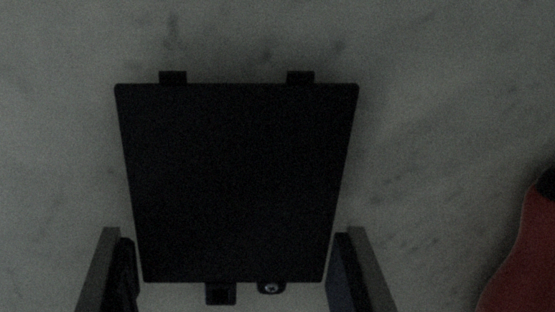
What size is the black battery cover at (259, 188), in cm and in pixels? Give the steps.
Actual size ≈ 4.4 cm
Opposite edges: (129, 188), (340, 188)
Apparent size = 340 − 129 = 211 px
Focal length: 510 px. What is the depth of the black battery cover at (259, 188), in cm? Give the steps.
Depth = focal length × actual size ÷ apparent size = 510 × 4.4 ÷ 211 = 10.6 cm
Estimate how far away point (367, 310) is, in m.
0.100
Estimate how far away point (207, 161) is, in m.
0.103
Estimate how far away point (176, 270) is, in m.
0.124
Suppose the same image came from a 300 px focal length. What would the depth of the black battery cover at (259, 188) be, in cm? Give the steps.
Depth = focal length × actual size ÷ apparent size = 300 × 4.4 ÷ 211 = 6.3 cm
